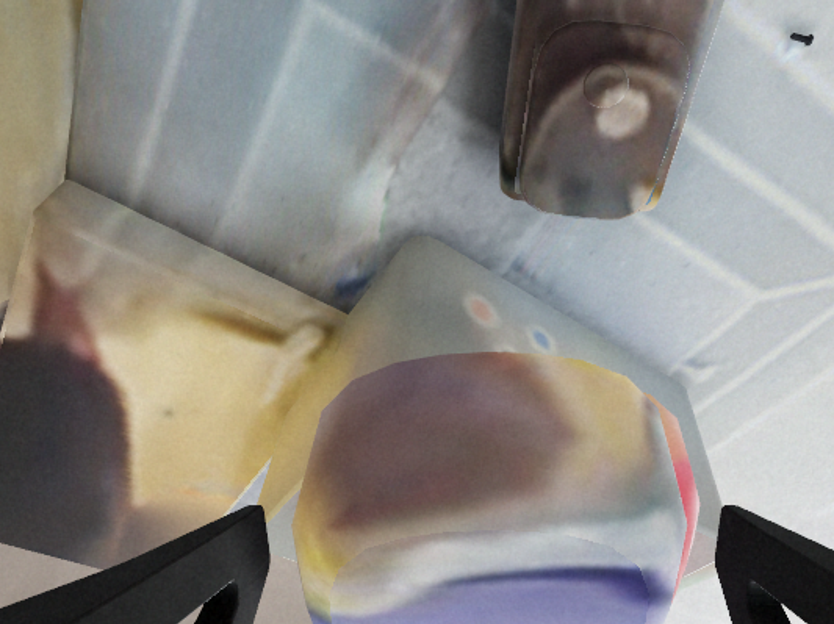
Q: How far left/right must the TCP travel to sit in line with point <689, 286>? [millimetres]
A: right: 73 mm
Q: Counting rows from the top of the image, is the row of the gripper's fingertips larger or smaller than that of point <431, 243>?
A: larger
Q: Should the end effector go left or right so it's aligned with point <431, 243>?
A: left
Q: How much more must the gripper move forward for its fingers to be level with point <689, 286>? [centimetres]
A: 11.8 cm
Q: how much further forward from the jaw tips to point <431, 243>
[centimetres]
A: 10.4 cm
